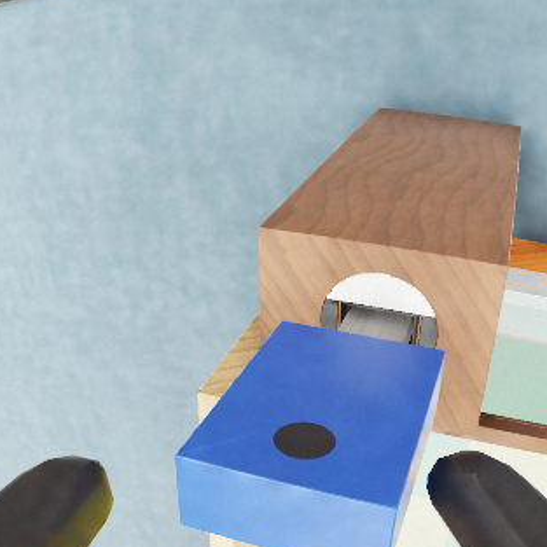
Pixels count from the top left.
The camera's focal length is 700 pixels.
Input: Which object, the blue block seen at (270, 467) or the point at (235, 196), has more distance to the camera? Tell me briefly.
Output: Farther: the point at (235, 196)
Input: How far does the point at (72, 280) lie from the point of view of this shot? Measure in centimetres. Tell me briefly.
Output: Around 29.9 centimeters.
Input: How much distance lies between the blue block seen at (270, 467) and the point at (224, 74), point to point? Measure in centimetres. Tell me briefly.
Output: About 17.9 centimeters.
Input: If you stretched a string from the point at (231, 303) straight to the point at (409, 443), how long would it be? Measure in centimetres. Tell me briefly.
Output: Close to 19.2 centimeters.
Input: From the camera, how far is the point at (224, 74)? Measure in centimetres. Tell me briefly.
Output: Close to 23.4 centimeters.
